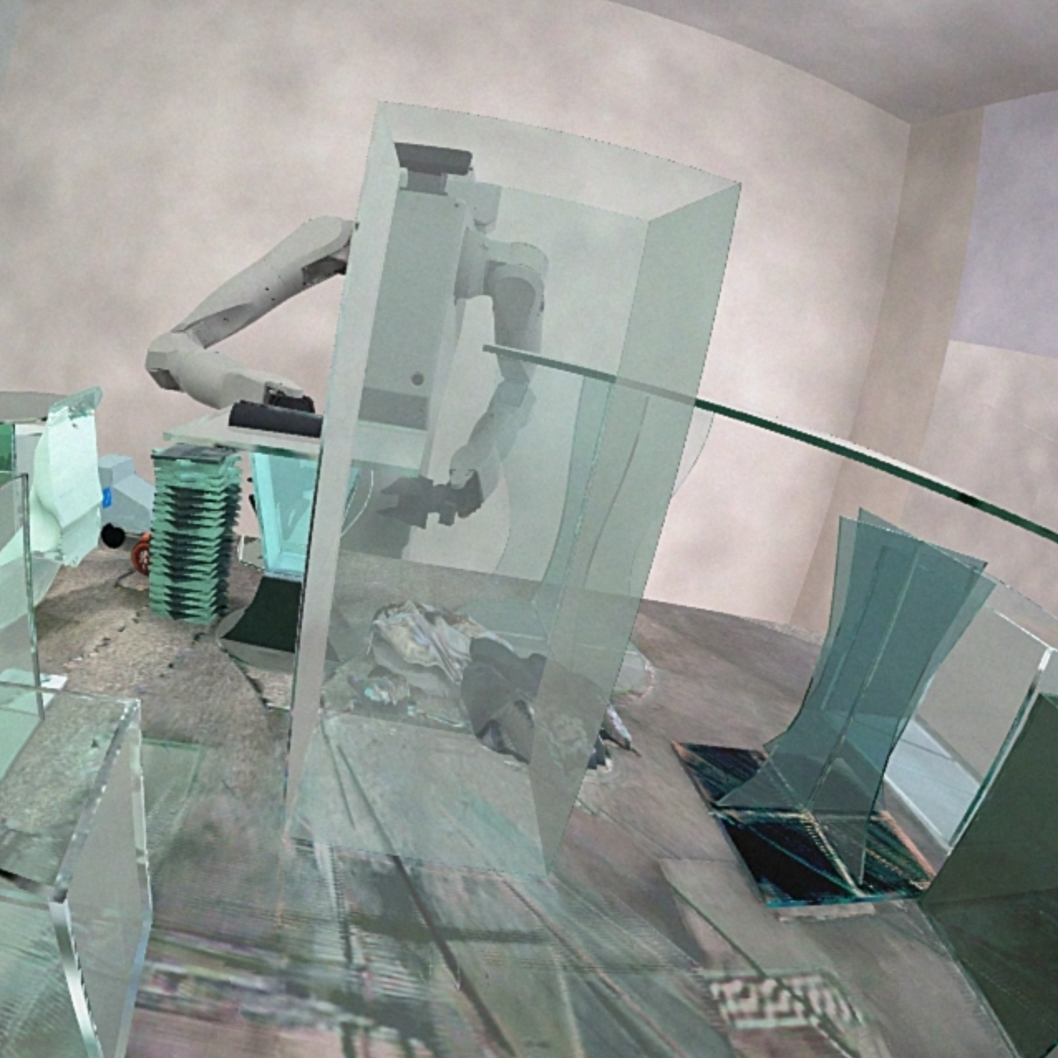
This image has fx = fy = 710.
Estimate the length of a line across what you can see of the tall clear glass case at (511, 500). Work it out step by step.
Physical span ≈ 24.7 cm
Opposite edges: (316, 463), (661, 529)
Span in the image = √((661 − 316)² + (529 − 463)²) = 351 px
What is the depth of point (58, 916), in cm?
25.7
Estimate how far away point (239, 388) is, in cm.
114.9
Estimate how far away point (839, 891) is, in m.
0.636
